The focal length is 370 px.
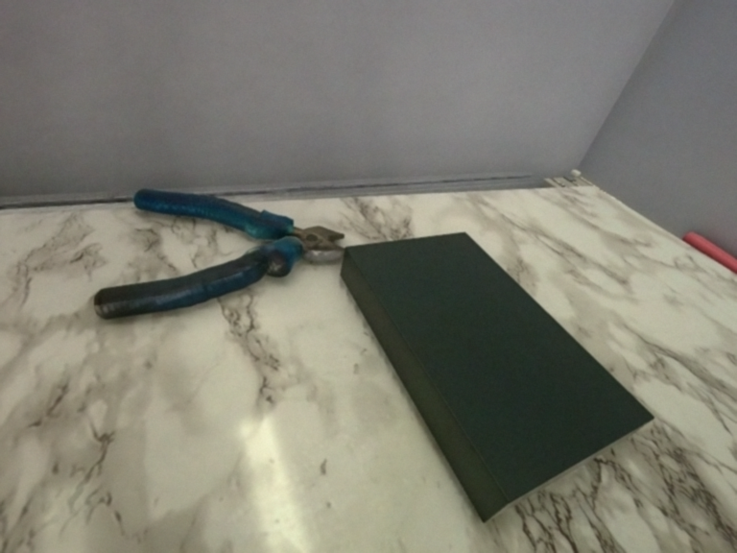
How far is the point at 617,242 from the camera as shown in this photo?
38.1 cm

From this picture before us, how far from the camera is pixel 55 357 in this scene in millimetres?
174

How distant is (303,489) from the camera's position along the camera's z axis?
0.153m

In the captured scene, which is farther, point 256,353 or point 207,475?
point 256,353

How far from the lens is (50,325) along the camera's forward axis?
0.186 meters

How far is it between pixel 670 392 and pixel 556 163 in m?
0.386

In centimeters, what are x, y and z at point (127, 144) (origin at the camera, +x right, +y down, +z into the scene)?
(-19.3, -10.6, 29.6)

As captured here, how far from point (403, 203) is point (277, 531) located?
281mm

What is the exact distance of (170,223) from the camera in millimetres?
265

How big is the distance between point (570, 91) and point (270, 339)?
473 millimetres

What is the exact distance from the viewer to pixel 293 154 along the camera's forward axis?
362 mm

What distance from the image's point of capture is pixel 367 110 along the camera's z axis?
0.366m

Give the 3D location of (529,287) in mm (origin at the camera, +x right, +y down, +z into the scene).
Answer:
(126, 9, 291)

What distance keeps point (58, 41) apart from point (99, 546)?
294 millimetres

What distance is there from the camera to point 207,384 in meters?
0.179

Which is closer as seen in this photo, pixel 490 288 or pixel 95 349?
pixel 95 349
